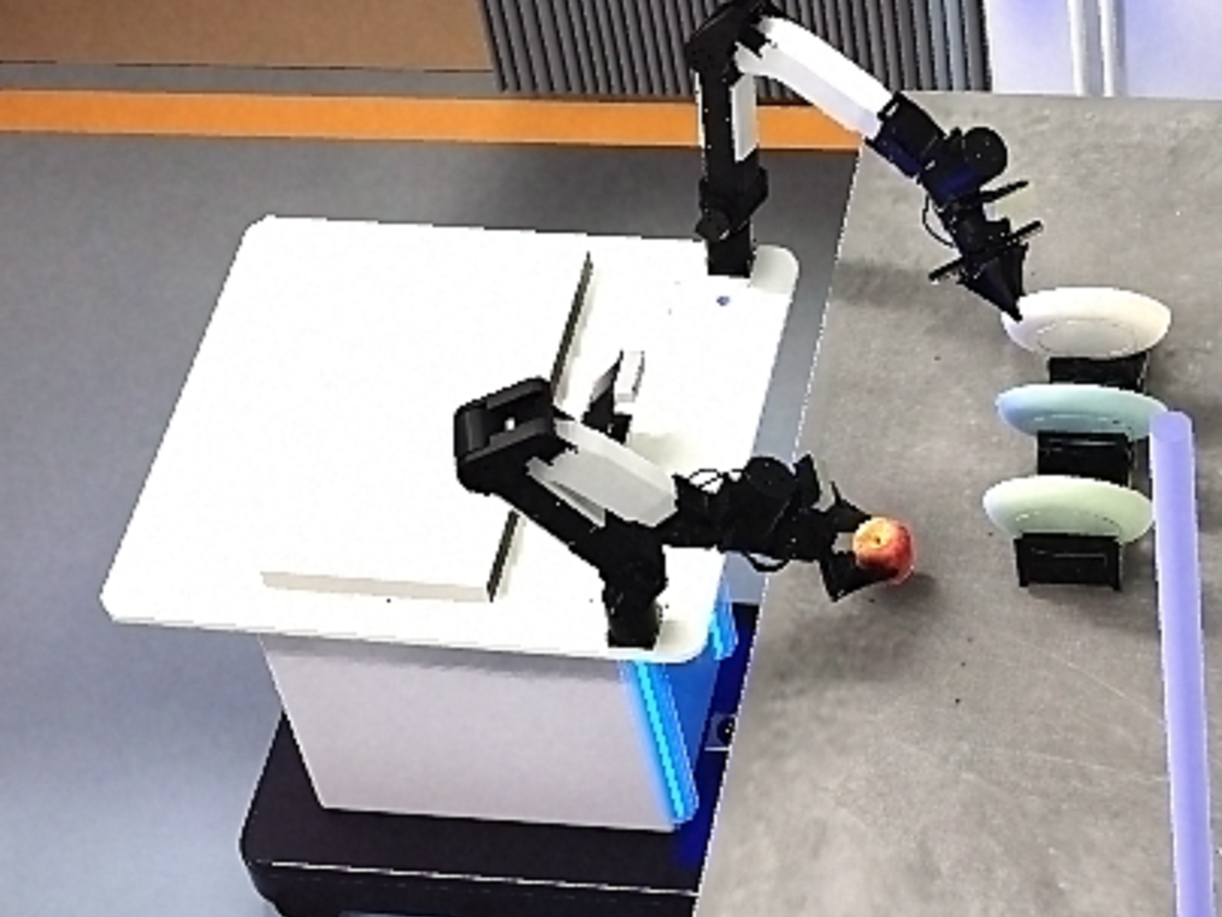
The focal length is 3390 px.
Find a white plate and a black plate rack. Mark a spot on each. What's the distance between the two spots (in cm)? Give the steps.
White plate: pixel (1075, 313), depth ≈ 388.9 cm
Black plate rack: pixel (1075, 564), depth ≈ 384.7 cm
Gap across the image ≈ 28.8 cm
Depth gap = 388.9 - 384.7 = 4.2 cm
Straight-line distance = √(gap across the image² + depth gap²) = √(28.8² + 4.2²) = 29.1 cm
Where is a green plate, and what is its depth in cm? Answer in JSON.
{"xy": [1048, 512], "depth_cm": 376.5}
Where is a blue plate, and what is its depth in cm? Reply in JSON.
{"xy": [1057, 407], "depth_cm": 383.6}
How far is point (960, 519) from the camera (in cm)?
395.5
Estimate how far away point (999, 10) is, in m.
5.201
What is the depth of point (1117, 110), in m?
4.396
